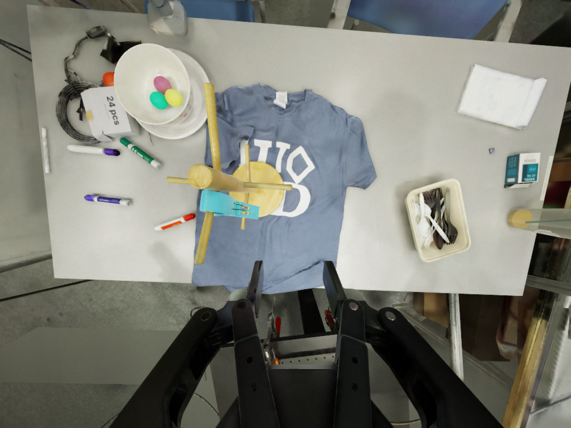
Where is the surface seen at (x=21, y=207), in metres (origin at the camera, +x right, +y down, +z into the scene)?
(-1.276, -0.034, 0.800)

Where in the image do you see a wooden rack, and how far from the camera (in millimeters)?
(247,181), 364 millimeters

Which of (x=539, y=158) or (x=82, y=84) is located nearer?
(x=82, y=84)

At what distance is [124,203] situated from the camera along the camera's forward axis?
1.573 ft

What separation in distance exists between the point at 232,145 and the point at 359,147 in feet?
1.21

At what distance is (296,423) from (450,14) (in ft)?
3.54

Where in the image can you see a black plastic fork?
(452,232)

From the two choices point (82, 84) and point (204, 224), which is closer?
point (204, 224)

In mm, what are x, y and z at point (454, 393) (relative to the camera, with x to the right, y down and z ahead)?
(66, 70, 64)

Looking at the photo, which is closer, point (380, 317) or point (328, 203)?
point (380, 317)

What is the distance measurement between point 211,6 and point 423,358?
1.19m

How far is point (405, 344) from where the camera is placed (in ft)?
0.26

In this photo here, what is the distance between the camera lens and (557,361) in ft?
1.98

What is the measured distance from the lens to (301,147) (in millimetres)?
487

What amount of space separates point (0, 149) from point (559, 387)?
247.4 centimetres

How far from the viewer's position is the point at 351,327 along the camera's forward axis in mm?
87

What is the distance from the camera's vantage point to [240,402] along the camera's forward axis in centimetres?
6.0

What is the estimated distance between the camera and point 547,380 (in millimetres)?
614

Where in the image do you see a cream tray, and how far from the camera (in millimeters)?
[460,214], 478 millimeters

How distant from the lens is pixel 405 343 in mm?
81
